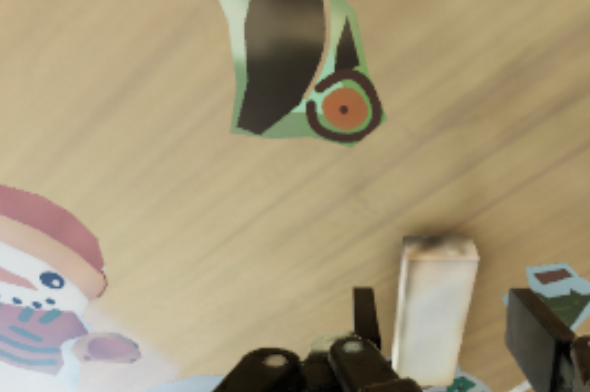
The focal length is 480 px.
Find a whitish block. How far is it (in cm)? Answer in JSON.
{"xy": [421, 322], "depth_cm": 19.3}
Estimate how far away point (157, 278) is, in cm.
19.8
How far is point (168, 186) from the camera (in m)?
0.171
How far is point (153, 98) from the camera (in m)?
0.152
